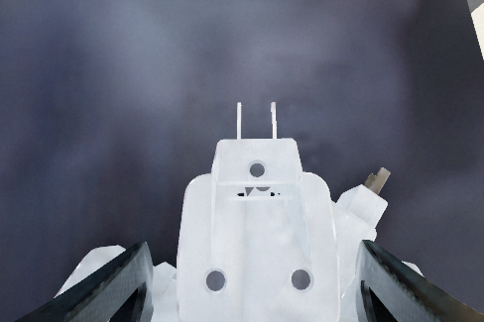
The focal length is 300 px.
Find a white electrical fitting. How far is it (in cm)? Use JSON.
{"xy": [278, 216], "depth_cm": 8.6}
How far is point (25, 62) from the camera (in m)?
0.165
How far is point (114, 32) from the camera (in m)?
0.177
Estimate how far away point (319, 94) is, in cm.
18.9
